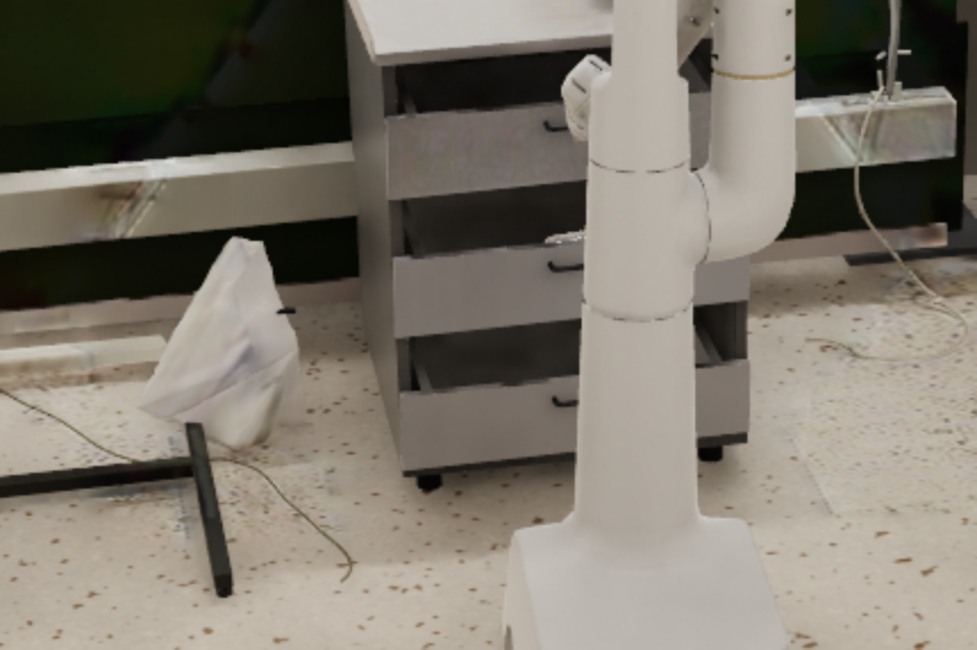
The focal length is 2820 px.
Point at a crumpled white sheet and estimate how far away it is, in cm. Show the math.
Location: (223, 335)
Endpoints: (184, 317), (302, 380)
Apparent span = √((302 − 184)² + (380 − 317)²) = 134 px
True span ≈ 23.2 cm
Depth = focal length × true span ÷ apparent span = 2820 × 23.2 ÷ 134 = 488.2 cm
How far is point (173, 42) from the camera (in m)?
5.032
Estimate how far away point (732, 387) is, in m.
4.686
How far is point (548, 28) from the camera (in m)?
4.478
